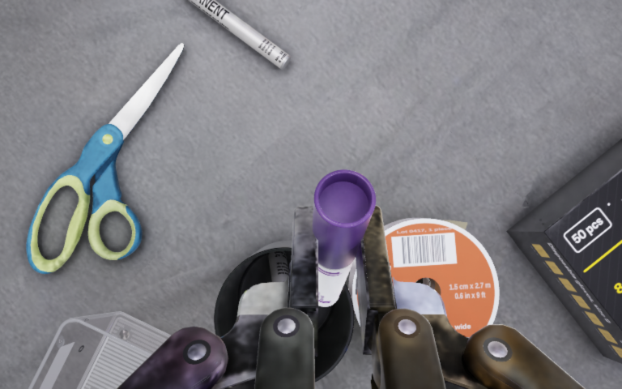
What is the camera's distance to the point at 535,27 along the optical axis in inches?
15.55

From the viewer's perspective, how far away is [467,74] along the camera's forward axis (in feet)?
1.280

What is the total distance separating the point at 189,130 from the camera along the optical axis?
0.385 metres

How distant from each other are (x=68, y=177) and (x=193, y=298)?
0.136m

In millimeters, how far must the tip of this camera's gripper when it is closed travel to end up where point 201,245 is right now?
254

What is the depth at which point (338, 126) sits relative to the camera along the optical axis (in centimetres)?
38.8

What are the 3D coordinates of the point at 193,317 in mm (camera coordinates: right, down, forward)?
(-94, 98, 379)

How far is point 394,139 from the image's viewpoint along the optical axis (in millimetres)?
387

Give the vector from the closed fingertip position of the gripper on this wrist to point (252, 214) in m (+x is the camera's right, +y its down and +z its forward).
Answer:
(-0.055, 0.004, 0.237)

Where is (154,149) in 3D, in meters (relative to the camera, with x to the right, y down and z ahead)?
(-0.127, -0.036, 0.383)

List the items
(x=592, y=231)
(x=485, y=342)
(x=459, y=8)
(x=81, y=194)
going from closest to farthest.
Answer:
(x=485, y=342)
(x=592, y=231)
(x=81, y=194)
(x=459, y=8)

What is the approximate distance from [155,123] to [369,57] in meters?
0.183

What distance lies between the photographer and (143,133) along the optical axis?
383 mm

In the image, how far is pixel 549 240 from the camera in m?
0.335

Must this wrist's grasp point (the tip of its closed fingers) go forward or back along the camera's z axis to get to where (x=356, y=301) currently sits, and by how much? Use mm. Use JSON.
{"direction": "forward", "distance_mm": 169}

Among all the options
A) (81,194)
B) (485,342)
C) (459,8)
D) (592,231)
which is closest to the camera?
(485,342)

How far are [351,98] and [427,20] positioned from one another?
0.091 metres

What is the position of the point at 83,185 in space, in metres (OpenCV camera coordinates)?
(-0.178, -0.007, 0.370)

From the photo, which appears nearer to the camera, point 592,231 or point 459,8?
point 592,231

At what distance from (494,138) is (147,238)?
297 millimetres

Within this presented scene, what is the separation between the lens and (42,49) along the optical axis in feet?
1.256

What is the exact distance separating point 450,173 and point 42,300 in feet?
1.135

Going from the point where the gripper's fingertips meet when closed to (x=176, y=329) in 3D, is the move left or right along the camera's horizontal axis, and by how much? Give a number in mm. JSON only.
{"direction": "left", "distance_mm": 115}

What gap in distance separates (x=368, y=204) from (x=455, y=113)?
303mm

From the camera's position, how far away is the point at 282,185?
1.264 feet

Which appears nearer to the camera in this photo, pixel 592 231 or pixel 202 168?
pixel 592 231

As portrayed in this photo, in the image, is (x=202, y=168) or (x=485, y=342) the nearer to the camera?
(x=485, y=342)
